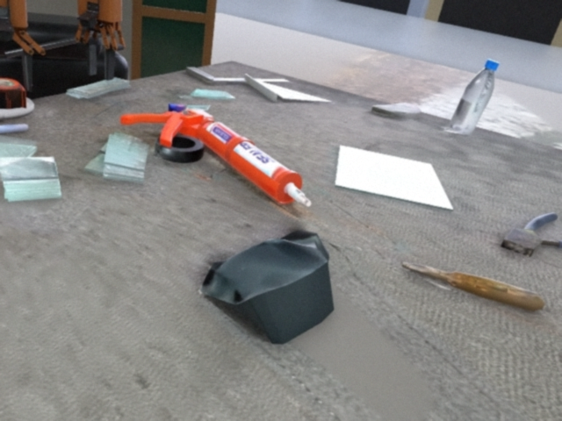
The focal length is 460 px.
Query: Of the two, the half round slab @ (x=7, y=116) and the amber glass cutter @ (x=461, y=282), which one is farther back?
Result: Farther: the half round slab
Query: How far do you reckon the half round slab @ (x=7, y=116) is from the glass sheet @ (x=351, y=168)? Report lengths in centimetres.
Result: Somewhere around 61.9 centimeters.
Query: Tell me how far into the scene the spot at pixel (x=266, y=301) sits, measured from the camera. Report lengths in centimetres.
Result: It's roughly 42.1 centimeters from the lens.
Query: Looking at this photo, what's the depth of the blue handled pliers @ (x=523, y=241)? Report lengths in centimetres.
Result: Depth: 69.5 centimeters.
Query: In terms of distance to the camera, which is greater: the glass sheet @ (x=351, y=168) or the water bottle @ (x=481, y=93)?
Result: The water bottle is further away.
